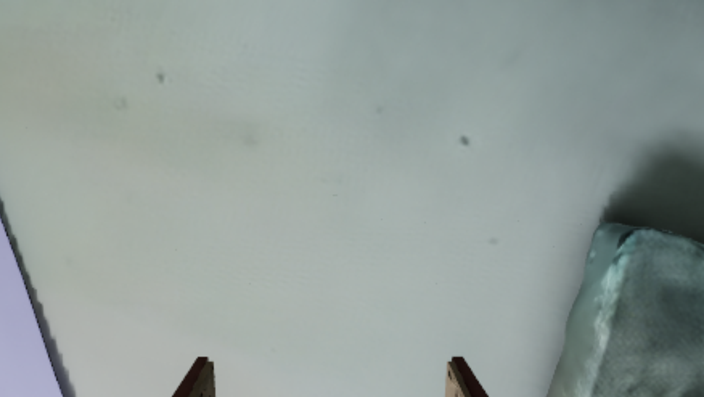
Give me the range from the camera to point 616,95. 0.172 metres
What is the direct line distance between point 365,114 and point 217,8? 0.079 metres
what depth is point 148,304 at 0.189 metres
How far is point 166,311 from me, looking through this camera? 0.189 metres
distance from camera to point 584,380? 0.165 metres
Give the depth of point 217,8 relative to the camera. 0.168 metres
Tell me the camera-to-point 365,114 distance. 0.174 metres
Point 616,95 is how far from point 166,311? 0.223 metres
